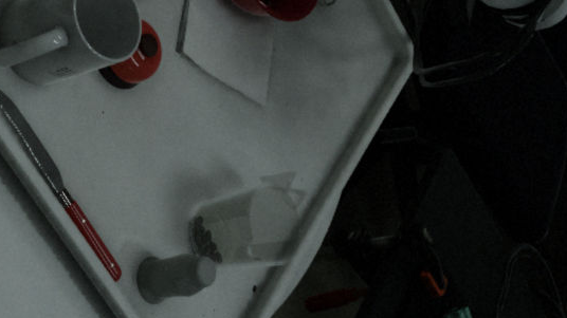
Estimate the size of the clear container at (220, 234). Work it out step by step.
Real size ≈ 10.8 cm
Opposite edges: (191, 224), (299, 217)
Size in pixels = √((299 - 191)² + (224 - 217)²) = 108 px
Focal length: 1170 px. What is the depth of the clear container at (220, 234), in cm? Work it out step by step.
Depth = focal length × real size / size in pixels = 1170 × 10.8 / 108 = 117.0 cm
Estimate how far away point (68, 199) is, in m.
1.04
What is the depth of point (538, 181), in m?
2.44
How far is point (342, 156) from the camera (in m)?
1.41
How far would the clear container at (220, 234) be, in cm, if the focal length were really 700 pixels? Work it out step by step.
Depth = focal length × real size / size in pixels = 700 × 10.8 / 108 = 70.0 cm
